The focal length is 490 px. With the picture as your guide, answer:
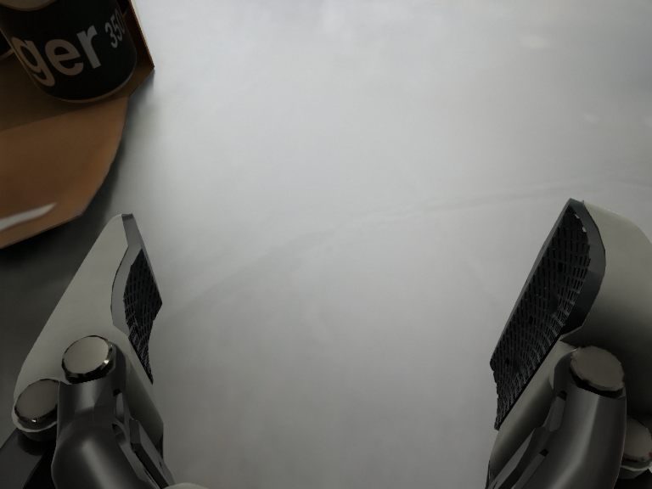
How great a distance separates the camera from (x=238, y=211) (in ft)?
0.78

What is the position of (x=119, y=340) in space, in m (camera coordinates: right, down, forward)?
(-0.039, 0.018, 0.093)

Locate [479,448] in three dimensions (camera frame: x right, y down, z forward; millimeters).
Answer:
(57, 76, 184)

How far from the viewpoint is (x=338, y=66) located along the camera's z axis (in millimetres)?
287

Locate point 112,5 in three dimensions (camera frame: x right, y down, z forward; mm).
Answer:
(-106, -118, 244)

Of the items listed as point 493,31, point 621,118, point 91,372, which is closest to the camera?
point 91,372

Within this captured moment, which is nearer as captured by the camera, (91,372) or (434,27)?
(91,372)

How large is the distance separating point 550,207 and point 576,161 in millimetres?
34

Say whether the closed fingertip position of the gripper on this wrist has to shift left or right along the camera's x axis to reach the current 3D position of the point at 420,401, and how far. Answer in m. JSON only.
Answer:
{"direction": "right", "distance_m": 0.033}

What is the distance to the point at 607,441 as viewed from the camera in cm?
6.7

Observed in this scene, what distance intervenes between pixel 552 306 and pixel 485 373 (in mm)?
107

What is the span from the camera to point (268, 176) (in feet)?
0.81

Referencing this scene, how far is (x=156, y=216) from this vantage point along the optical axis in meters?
0.24

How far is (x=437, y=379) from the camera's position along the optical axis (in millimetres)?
197

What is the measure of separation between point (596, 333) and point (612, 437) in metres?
0.02

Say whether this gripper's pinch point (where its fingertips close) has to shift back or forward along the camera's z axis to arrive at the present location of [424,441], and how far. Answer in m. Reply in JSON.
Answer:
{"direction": "forward", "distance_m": 0.053}

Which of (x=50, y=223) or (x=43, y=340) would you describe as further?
(x=50, y=223)

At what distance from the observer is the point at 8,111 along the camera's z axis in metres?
0.27

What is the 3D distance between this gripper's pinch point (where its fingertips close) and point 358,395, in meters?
0.09

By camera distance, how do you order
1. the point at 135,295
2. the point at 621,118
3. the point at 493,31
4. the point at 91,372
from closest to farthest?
the point at 91,372
the point at 135,295
the point at 621,118
the point at 493,31

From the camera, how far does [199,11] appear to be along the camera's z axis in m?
0.31

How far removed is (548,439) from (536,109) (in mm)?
239

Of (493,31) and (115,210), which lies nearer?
(115,210)

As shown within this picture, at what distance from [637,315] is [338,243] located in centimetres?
15.6

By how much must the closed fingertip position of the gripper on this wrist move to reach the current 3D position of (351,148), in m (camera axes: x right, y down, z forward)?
(0.009, -0.042, 0.125)

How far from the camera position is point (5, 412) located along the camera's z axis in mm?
191

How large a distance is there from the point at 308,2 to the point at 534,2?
0.14 meters
